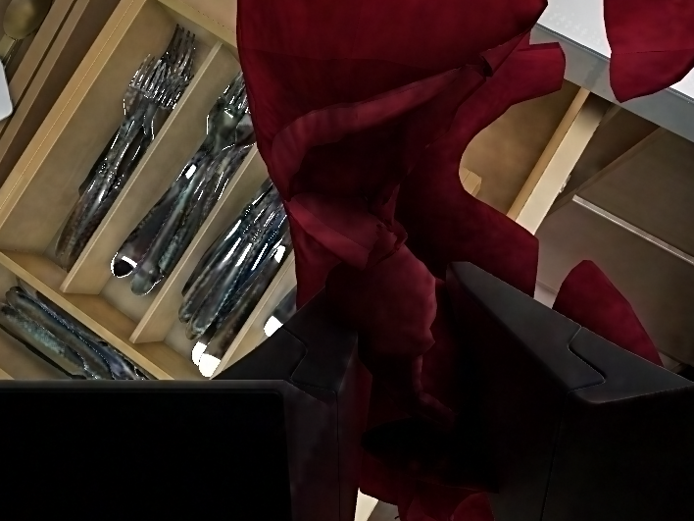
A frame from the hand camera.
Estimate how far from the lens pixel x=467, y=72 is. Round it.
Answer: 0.07 m
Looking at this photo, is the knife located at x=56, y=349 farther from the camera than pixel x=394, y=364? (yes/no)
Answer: yes
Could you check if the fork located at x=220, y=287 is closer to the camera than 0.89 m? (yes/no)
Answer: yes
